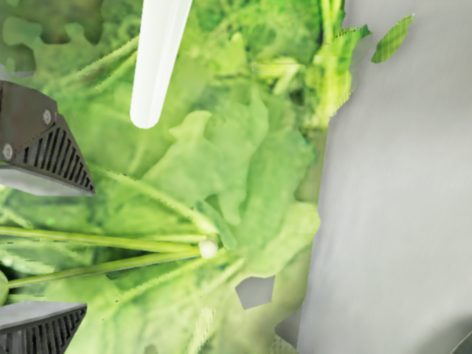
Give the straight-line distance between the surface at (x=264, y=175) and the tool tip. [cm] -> 10.9 cm
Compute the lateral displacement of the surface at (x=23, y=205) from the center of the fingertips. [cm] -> 2.8 cm to the left
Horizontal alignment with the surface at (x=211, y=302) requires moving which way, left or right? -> right
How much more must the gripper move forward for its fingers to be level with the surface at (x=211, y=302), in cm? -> 4.4 cm
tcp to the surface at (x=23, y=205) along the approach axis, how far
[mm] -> 15 mm
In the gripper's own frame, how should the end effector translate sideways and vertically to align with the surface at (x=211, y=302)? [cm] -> 6.0 cm to the right; 2.7 cm down
